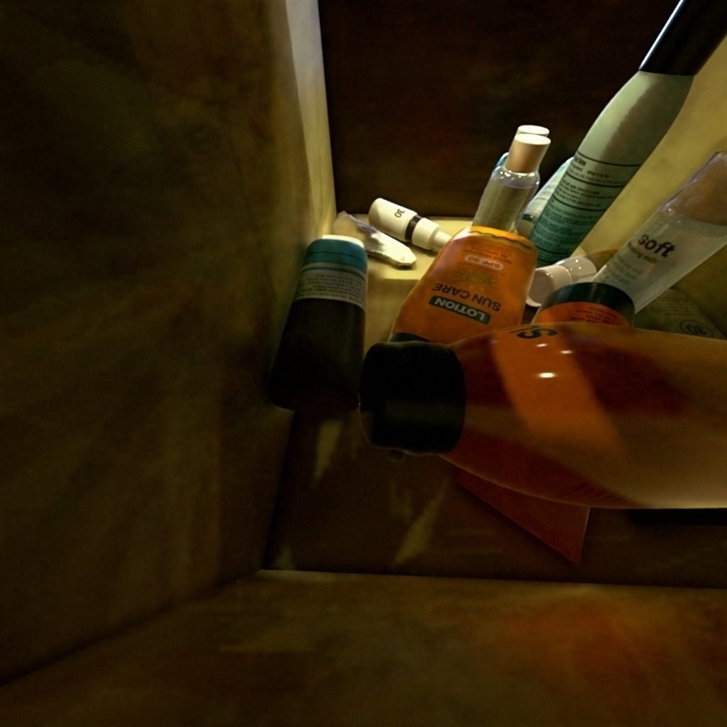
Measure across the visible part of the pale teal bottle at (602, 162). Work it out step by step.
True size ~ 4.0 cm
Opposite edges: (580, 146), (629, 182)
Size in the image = sqrt((629 - 580)**2 + (182 - 146)**2) = 61 px
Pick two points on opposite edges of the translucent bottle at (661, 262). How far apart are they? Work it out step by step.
True size ~ 3.5 cm
Opposite edges: (633, 235), (680, 279)
Size in the image = sqrt((680 - 633)**2 + (279 - 235)**2) = 64 px
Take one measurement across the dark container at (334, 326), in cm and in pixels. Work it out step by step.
True size ~ 4.1 cm
Opposite edges: (286, 321), (366, 330)
Size in the image = sqrt((366 - 286)**2 + (330 - 321)**2) = 81 px
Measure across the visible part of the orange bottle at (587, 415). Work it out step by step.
True size ~ 4.9 cm
Opposite edges: (581, 505), (595, 323)
Size in the image = sqrt((595 - 581)**2 + (505 - 323)**2) = 183 px
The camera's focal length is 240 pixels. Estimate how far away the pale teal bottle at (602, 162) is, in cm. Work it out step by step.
Depth = focal length * true size / size in the image = 240 * 4.0 / 61 = 15.7 cm
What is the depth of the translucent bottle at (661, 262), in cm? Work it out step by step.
Depth = focal length * true size / size in the image = 240 * 3.5 / 64 = 13.1 cm
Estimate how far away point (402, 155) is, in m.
0.24
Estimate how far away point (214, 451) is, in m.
0.07
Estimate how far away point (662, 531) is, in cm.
11.4
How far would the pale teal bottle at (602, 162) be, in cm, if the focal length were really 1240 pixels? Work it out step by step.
Depth = focal length * true size / size in the image = 1240 * 4.0 / 61 = 81.3 cm
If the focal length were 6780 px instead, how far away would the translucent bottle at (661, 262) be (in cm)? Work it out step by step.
Depth = focal length * true size / size in the image = 6780 * 3.5 / 64 = 370.8 cm
